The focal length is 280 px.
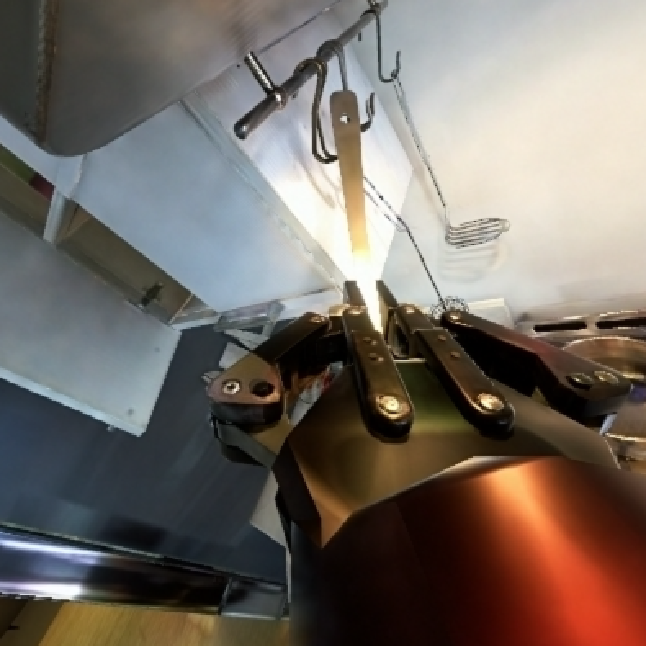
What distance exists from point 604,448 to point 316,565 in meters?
0.074

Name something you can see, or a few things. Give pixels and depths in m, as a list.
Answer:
- hanging kitchen utensil (501, 221): 0.432 m
- pale flat panel (154, 169): 0.272 m

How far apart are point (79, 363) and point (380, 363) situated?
602 mm

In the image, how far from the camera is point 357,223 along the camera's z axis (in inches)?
6.79

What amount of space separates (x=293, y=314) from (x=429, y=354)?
0.352 m

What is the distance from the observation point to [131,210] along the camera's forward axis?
347 millimetres

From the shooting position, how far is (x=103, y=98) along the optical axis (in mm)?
71

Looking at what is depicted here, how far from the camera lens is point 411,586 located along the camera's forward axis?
0.035 meters

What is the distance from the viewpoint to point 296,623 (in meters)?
0.049

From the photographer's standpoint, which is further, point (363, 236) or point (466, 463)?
point (363, 236)

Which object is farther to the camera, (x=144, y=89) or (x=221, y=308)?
(x=221, y=308)

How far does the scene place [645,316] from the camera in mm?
549

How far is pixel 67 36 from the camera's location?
0.147 ft

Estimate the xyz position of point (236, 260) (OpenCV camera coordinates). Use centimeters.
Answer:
(-11.9, -8.9, 36.5)

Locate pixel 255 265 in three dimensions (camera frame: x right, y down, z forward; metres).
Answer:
(-0.090, -0.081, 0.359)

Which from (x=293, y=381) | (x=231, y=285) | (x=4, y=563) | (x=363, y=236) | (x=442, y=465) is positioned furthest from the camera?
(x=4, y=563)

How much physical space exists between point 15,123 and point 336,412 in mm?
115

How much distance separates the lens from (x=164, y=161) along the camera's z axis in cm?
25.9
